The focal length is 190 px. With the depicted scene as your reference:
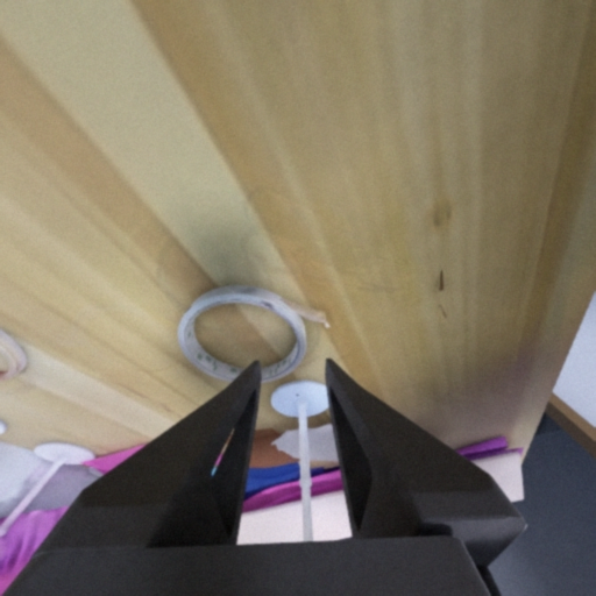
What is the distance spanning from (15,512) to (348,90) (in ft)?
1.508

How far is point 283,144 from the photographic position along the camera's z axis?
8.7 centimetres

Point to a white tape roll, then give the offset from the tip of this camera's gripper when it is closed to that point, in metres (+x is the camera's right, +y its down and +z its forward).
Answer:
[289, 316], offset (-0.003, -0.029, 0.014)

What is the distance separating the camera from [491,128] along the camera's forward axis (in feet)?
0.286

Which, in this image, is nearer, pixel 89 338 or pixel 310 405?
pixel 89 338

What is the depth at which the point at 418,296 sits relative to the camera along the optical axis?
0.446ft

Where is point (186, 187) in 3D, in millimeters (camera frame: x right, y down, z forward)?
(-55, -55, 95)

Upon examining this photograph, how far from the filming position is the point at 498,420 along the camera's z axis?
24.6cm

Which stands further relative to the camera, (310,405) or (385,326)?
(310,405)

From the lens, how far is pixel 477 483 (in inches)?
1.45

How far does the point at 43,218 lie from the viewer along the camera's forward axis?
10.0 cm

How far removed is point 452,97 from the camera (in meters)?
0.081

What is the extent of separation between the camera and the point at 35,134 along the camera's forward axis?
8.2cm

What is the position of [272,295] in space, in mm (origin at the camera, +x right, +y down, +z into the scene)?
(-17, -2, 126)

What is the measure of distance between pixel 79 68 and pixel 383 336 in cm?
21.1

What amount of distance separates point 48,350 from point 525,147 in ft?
1.088

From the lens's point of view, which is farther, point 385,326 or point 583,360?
point 583,360

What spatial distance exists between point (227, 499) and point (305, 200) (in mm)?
133
